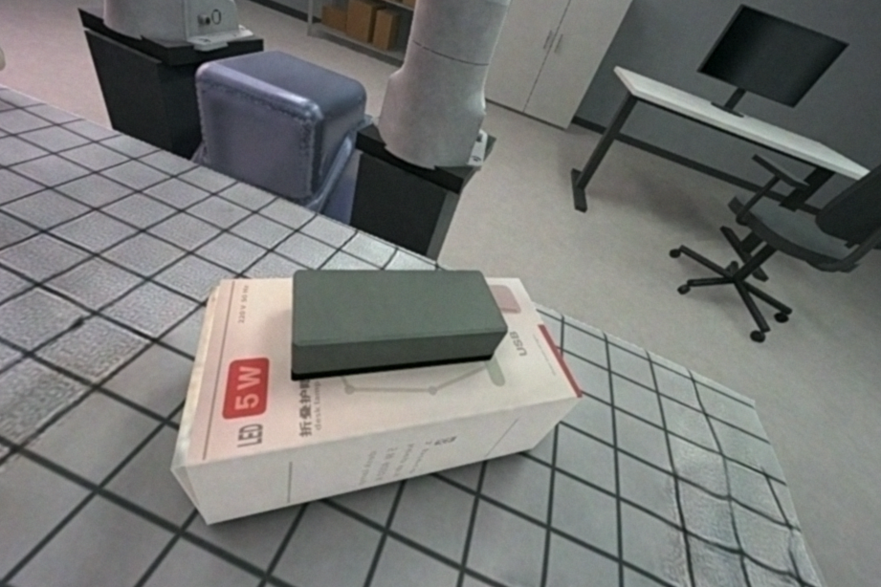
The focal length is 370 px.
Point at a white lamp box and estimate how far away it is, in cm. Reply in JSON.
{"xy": [319, 430], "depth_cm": 16.2}
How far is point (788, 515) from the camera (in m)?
0.283
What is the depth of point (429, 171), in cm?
51.8
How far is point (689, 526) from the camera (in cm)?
25.6
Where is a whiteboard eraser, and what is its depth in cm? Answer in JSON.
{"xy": [419, 309], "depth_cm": 19.2}
